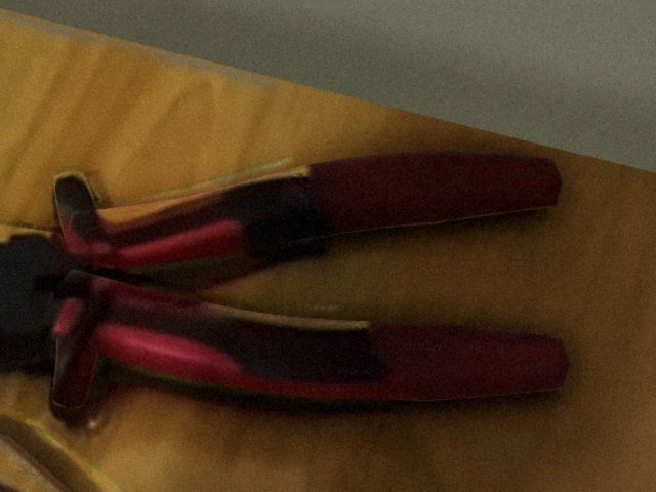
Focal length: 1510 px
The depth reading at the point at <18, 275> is 13 inches.
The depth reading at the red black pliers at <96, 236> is 13 inches.
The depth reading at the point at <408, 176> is 13 inches.
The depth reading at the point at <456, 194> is 13 inches.
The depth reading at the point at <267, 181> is 13 inches.
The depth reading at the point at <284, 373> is 13 inches.
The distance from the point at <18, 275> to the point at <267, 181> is 2 inches.
